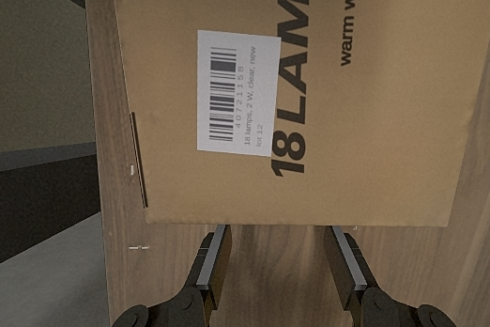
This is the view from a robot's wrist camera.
### I need to line up with the spot at (479, 292). How far sideways?
(A) left 0.23 m
(B) right 0.23 m
(B) right 0.23 m

### I need to line up with the spot at (380, 248). How far sideways?
(A) left 0.11 m
(B) right 0.11 m
(B) right 0.11 m

### Am I to the right of the spot at (107, 252), meaning I should slide left?
(A) Yes
(B) No
(A) Yes

### How much do I need to move up or down, in my own frame, to center the gripper on the spot at (380, 248)?
(A) up 0.07 m
(B) down 0.07 m
(B) down 0.07 m

